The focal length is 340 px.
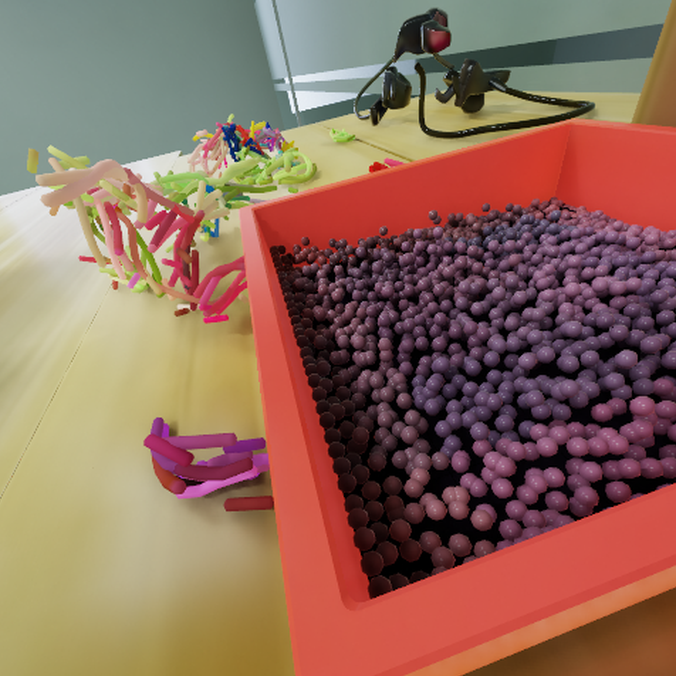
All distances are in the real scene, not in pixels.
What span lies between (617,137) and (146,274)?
0.997 ft

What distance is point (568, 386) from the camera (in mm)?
97

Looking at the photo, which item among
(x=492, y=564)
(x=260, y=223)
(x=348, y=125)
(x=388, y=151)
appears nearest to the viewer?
(x=492, y=564)

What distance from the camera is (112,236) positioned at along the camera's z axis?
0.759 ft

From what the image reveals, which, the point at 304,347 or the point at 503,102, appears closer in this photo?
the point at 304,347

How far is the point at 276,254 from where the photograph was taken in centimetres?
21.8

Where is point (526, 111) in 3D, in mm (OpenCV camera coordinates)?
(324, -370, 629)

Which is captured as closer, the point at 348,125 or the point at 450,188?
the point at 450,188

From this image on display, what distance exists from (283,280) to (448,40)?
0.50m

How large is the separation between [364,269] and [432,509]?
0.471ft

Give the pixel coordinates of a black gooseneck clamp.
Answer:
(470, 85)

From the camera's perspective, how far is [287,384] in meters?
0.08

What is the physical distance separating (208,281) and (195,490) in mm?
123

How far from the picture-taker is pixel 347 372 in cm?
12.5

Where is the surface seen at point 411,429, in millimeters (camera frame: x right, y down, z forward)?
(23, 30, 99)

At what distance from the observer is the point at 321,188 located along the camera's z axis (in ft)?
0.74

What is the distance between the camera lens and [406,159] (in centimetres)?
52.6

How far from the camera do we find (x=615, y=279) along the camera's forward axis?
0.14 metres
